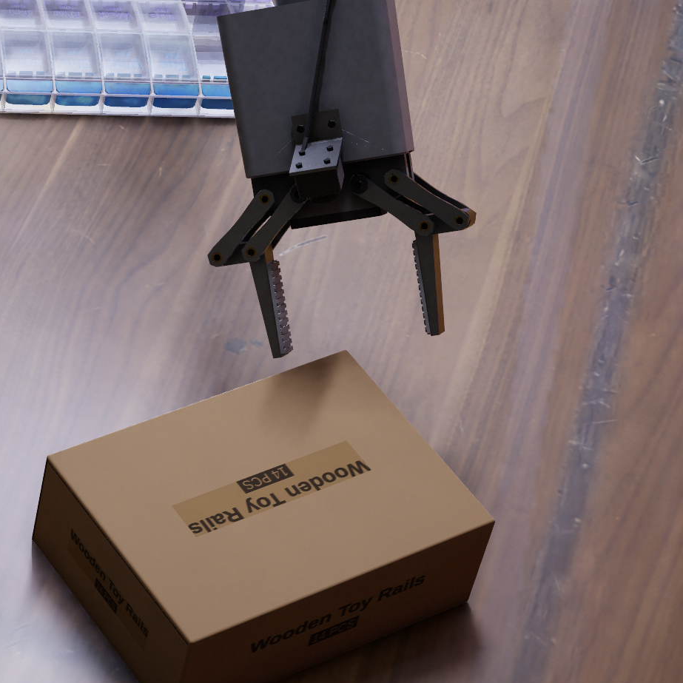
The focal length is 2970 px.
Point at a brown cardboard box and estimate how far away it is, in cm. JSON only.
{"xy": [277, 553], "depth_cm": 158.7}
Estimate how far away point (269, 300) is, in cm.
169.8
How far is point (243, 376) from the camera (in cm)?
177.9
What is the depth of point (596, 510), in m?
1.748
